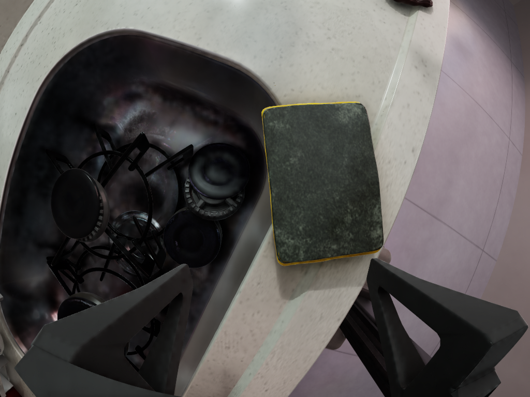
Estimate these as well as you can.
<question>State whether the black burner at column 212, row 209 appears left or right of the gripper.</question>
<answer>Left</answer>
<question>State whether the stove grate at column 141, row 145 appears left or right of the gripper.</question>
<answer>Left</answer>
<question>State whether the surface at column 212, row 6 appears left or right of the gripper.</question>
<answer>Left</answer>
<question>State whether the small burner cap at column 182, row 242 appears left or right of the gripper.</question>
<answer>Left</answer>
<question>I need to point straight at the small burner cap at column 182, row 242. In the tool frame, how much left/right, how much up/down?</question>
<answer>Left by 11.2 cm, down by 8.6 cm</answer>
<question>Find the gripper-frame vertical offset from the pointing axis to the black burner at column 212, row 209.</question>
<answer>Down by 4.8 cm</answer>
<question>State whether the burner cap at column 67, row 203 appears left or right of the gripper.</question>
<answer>Left</answer>
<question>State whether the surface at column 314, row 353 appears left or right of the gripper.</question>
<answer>Right</answer>
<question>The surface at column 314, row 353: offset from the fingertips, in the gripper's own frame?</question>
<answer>Right by 3.5 cm, down by 11.9 cm, forward by 2.5 cm</answer>
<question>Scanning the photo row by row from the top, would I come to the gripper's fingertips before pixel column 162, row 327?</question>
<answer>Yes</answer>
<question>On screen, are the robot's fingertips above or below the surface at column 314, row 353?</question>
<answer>Above</answer>
